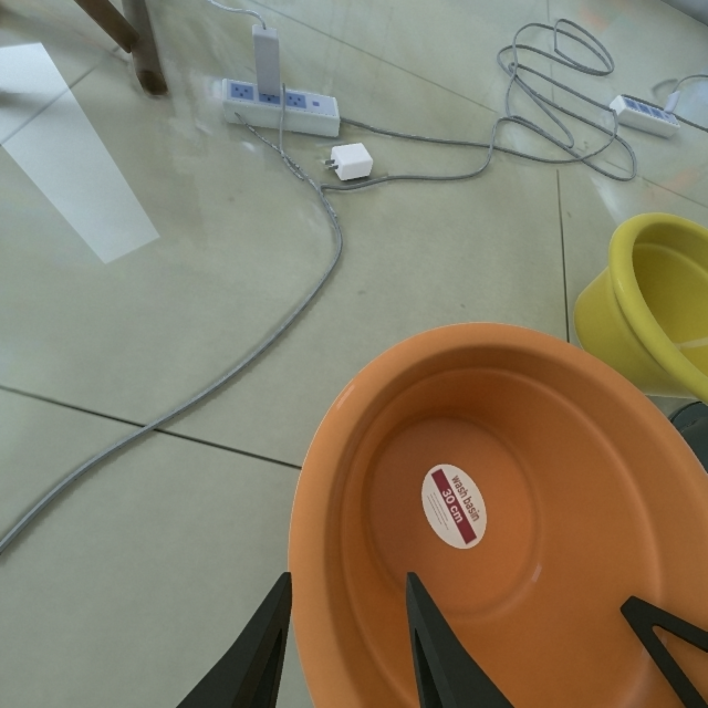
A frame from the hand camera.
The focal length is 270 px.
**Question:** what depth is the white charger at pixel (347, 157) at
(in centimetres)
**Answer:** 41.9 cm.

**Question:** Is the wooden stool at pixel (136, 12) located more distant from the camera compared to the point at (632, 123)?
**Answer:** No.

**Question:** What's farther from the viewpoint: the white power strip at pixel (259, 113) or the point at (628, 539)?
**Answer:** The white power strip at pixel (259, 113).

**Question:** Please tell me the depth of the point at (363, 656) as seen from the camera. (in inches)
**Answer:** 6.3 in.

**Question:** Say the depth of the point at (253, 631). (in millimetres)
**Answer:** 76 mm.

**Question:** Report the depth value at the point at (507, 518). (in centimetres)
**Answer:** 27.6 cm.

